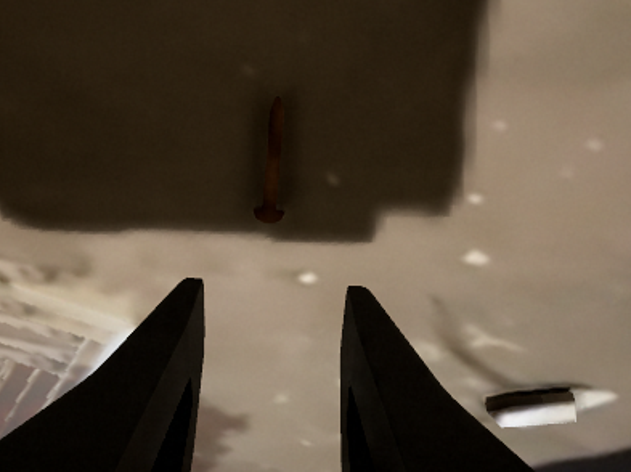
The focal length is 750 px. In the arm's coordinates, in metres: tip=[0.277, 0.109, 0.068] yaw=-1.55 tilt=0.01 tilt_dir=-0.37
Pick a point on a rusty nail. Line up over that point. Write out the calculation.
Rusty nail: at (265, 207)
Spot straight below the gripper: (279, 198)
Gap right in the image: about -0.003 m
Gap up in the image: about 0.001 m
Image right, in the arm's axes = (cos(yaw), sin(yaw)) = (cos(-1.55), sin(-1.55)) = (0.021, -1.000)
Image up, in the arm's axes = (-sin(yaw), cos(yaw)) = (1.000, 0.021)
Move = gap right * image right + gap up * image up = -0.003 * (0.021, -1.000) + 0.001 * (1.000, 0.021) = (0.001, 0.003) m
Target = tip + move = (0.277, 0.109) + (0.001, 0.003) = (0.278, 0.112) m
Distance to move = sqrt(0.001^2 + 0.003^2) = 0.003 m
Lined up before moving (within 0.02 m)? 0.003 < 0.02, so yes
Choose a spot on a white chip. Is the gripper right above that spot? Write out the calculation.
White chip: at (514, 408)
Spot straight below the gripper: (279, 198)
Gap right in the image: about 0.054 m
Gap up in the image: about -0.051 m
Image right, in the arm's axes = (cos(yaw), sin(yaw)) = (cos(-1.55), sin(-1.55)) = (0.021, -1.000)
Image up, in the arm's axes = (-sin(yaw), cos(yaw)) = (1.000, 0.021)
Move = gap right * image right + gap up * image up = 0.054 * (0.021, -1.000) + (-0.051) * (1.000, 0.021) = (-0.050, -0.055) m
Target = tip + move = (0.277, 0.109) + (-0.050, -0.055) = (0.227, 0.054) m
Distance to move = sqrt((-0.050)^2 + (-0.055)^2) = 0.074 m
Lined up (within 0.02 m)? 0.074 >= 0.02, so no
